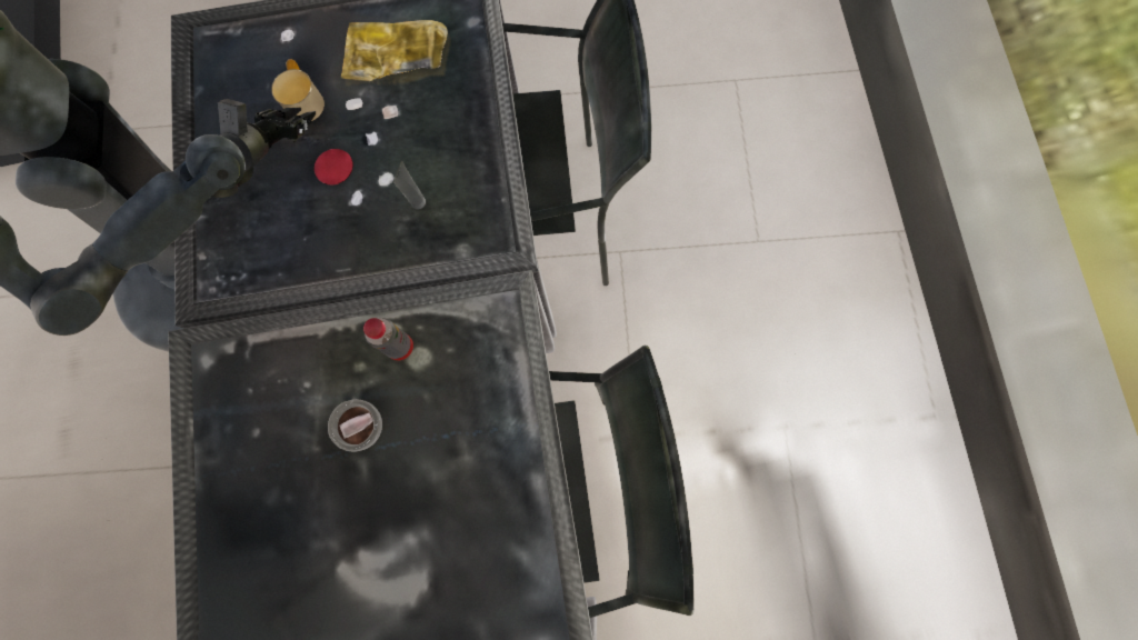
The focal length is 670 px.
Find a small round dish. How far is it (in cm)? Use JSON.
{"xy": [373, 432], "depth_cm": 136.4}
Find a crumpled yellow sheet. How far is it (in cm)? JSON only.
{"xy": [409, 48], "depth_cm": 161.3}
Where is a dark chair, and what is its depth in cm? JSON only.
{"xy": [619, 80], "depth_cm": 156.6}
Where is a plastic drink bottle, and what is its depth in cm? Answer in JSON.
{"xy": [399, 349], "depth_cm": 136.0}
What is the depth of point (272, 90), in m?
1.521
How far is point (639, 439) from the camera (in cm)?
136.0
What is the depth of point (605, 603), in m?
1.356
